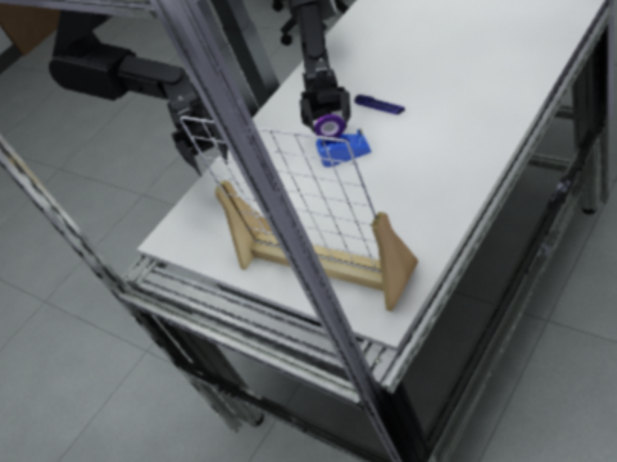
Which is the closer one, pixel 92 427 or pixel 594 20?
pixel 594 20

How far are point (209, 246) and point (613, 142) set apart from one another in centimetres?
157.8

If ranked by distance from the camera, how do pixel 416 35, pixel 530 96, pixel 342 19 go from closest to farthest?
1. pixel 530 96
2. pixel 416 35
3. pixel 342 19

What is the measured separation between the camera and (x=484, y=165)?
4.751ft

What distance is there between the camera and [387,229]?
119.4 cm

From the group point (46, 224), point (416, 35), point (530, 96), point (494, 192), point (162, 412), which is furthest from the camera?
point (46, 224)

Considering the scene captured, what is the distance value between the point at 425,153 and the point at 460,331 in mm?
762

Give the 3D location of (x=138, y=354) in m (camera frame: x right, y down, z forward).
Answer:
(-0.590, 0.430, 2.439)

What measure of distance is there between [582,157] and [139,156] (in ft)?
6.72

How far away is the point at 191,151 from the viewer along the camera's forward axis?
4.888 ft

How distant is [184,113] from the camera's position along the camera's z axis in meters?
1.40

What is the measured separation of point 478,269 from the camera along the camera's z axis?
2.22 metres

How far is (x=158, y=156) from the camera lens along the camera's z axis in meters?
3.21

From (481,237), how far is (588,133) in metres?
0.79

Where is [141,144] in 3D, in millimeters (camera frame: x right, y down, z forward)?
(-783, -408, 3314)

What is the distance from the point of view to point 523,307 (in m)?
1.86

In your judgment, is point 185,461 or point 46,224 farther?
point 46,224

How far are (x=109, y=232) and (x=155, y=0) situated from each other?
2.38 m

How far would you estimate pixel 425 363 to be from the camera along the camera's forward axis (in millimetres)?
2053

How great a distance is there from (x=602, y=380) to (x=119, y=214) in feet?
6.66

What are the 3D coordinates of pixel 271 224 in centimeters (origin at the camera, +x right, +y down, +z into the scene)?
(-4.8, -0.8, 89.6)

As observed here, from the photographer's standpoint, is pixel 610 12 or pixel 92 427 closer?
pixel 610 12

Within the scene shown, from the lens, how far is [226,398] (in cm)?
197.3
